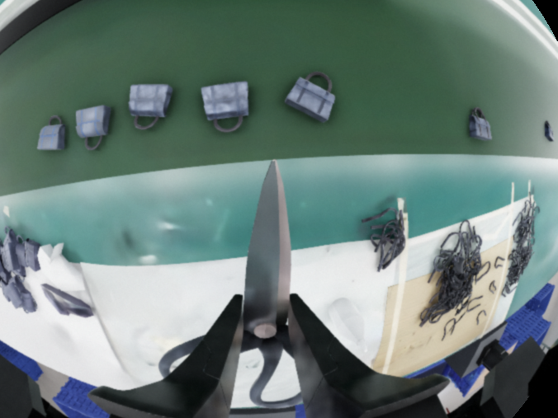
The doll purse seen at (230, 106): how far above or below the gripper axis, as the wrist camera sees it in mm?
94 mm up
How far must the fingertips go to be at the crumpled white wad seen at (55, 260) in mm?
312 mm
How far should I advance the hand so its fingertips are level with the doll purse seen at (230, 106) in mm?
147 mm
Need the left-right offset of the doll purse seen at (230, 106) wrt the fingertips. Use mm.
27 mm to the left
how to center the jaws on pixel (191, 20)? left or right, up or down, how much
Use mm.
78 mm to the left, 207 mm up
I wonder which is closer to the gripper fingertips, pixel (103, 321) or pixel (190, 287).
pixel (190, 287)
What's the distance to pixel (191, 20) from the camera position in mm?
213 mm
